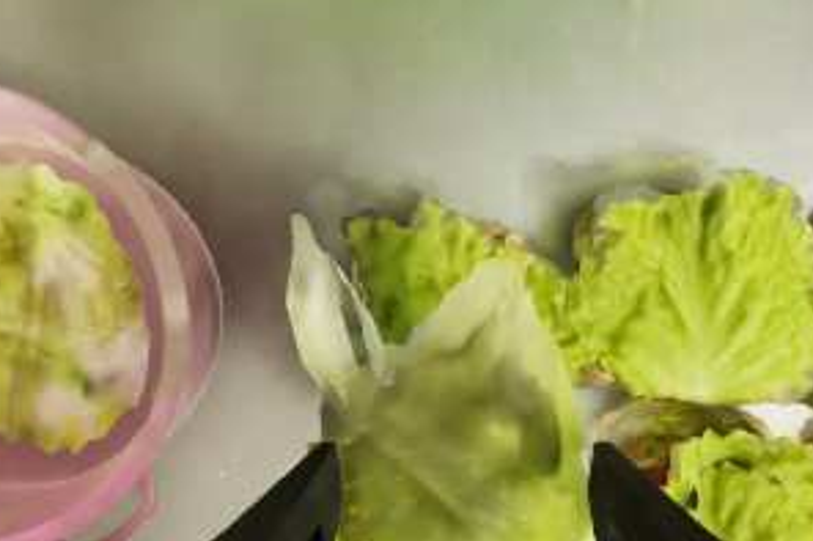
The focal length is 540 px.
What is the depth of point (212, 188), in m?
0.26
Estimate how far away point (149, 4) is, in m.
0.25
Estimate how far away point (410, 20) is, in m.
0.26
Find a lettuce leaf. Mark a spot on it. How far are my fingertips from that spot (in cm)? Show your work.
Where the fingertips would meet: pixel (465, 470), depth ≈ 10.9 cm
Lettuce leaf: pixel (28, 289), depth ≈ 22.6 cm
Ahead = object depth - fingertip depth = 22.6 - 10.9 = 11.7 cm
Right of the fingertips ≈ -18.5 cm
Down from the fingertips ≈ -3.4 cm
Distance = √(ahead² + right² + down²) = √(11.7² + (-18.5)² + (-3.4)²) = 22.2 cm
